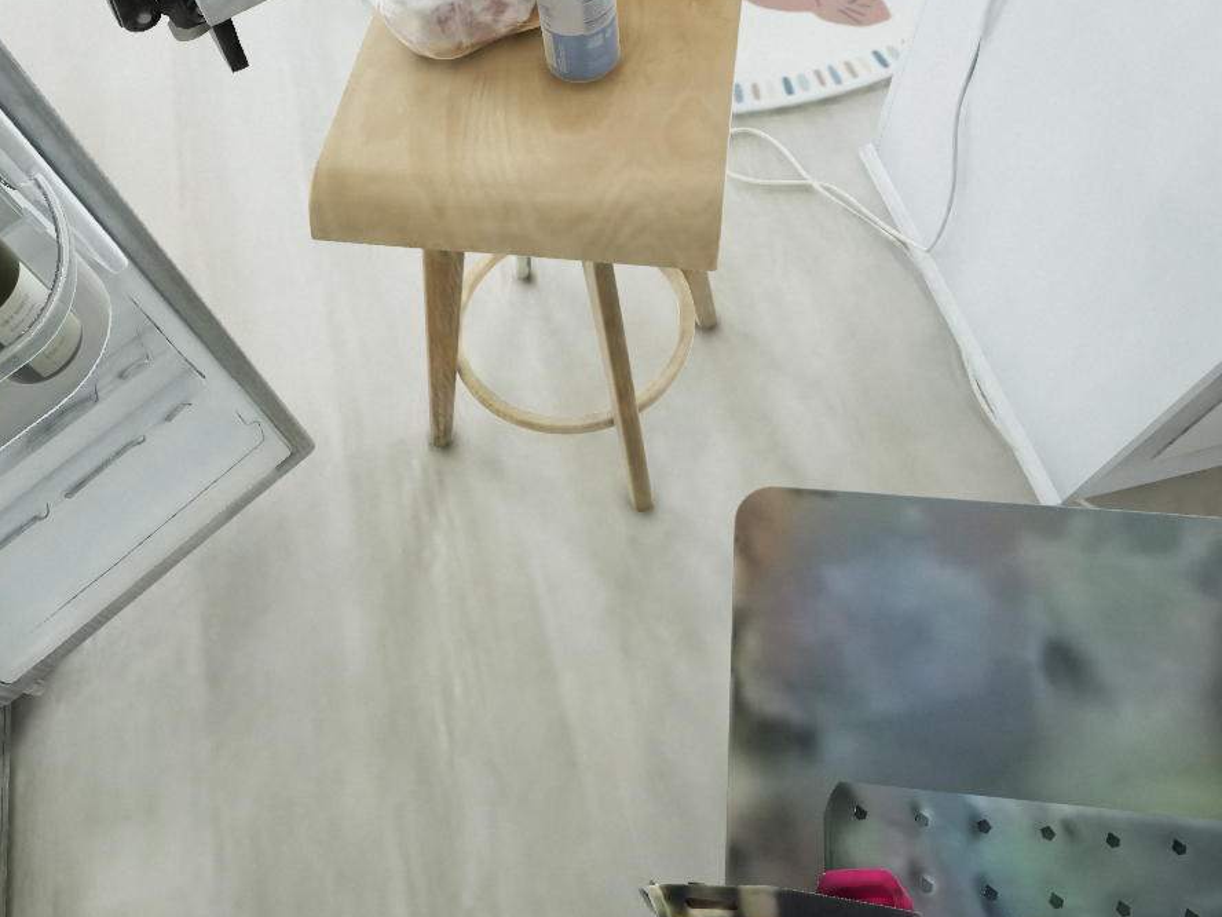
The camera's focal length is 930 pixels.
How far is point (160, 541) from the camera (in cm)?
112.0
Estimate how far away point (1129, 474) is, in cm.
113.0
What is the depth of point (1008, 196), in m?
1.125
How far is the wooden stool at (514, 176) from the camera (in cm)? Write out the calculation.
Physical size ≈ 34.9 cm
Endpoints: (318, 159), (725, 195)
Size in the image = √((725 - 318)² + (195 - 159)²) = 409 px
Depth = focal length × physical size / size in the image = 930 × 34.9 / 409 = 79.4 cm
